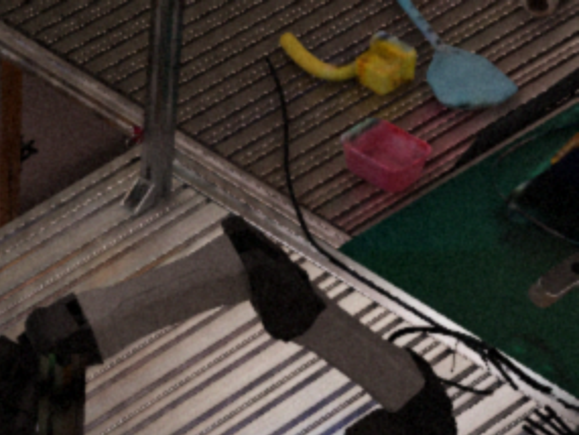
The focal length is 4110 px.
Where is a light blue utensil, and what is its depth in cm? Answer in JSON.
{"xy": [460, 80], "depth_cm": 537.0}
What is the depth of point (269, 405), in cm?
486.5
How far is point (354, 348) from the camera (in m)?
4.58
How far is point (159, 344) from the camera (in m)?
4.94
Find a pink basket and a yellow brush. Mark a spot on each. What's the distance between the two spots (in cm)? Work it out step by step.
Pink basket: pixel (370, 151), depth ≈ 528.8 cm
Yellow brush: pixel (380, 74), depth ≈ 536.3 cm
Gap across the image ≈ 10.7 cm
Depth gap = 536.3 - 528.8 = 7.5 cm
Distance = sqrt(gap across the image^2 + depth gap^2) = sqrt(10.7^2 + 7.5^2) = 13.1 cm
